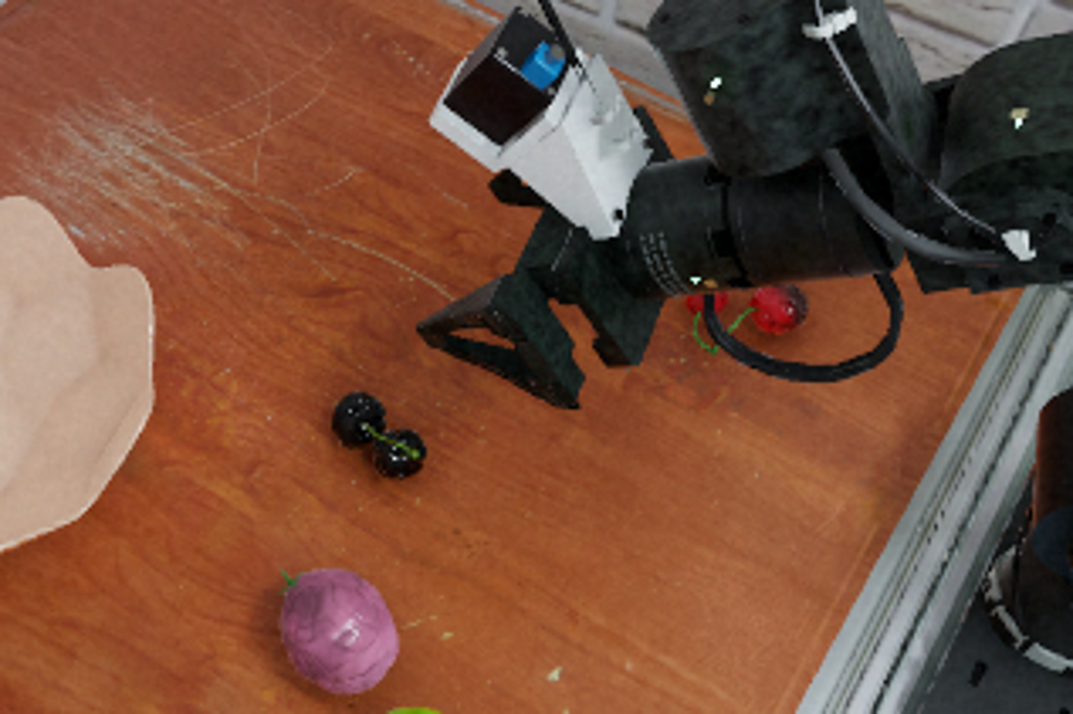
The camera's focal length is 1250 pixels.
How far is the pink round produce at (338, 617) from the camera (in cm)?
57.0
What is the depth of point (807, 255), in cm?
46.7
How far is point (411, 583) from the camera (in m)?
0.645
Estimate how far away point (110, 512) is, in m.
0.665
